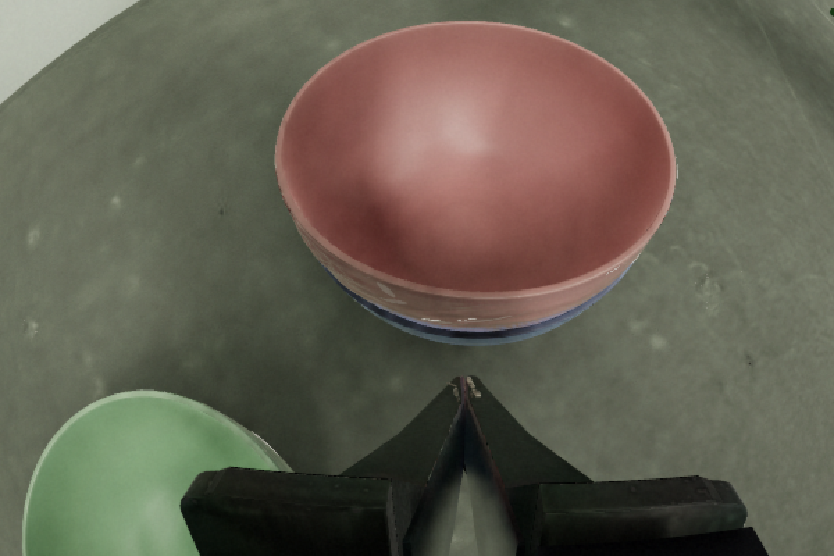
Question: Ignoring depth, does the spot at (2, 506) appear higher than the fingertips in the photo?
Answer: no

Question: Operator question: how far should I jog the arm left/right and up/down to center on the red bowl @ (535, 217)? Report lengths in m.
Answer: right by 0.033 metres and up by 0.023 metres

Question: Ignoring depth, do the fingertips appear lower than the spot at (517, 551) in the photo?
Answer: no

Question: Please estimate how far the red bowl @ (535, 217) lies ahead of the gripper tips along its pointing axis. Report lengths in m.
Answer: 0.120 metres

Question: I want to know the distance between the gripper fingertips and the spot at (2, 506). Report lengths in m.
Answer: 0.322 metres

